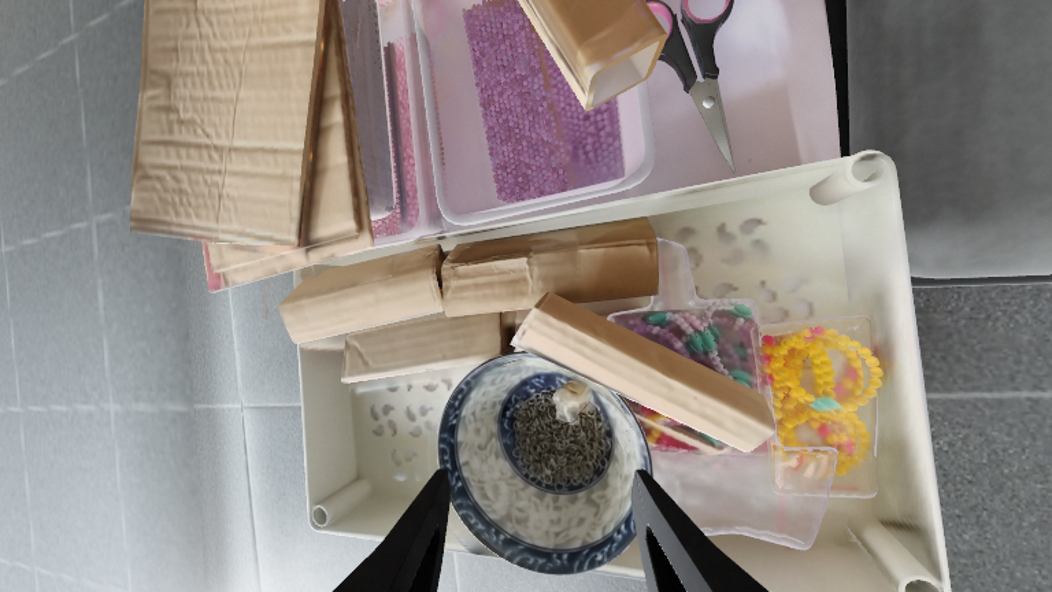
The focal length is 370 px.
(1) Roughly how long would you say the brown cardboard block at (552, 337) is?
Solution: ~11.6 cm
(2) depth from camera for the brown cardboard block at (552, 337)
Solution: ~16.8 cm
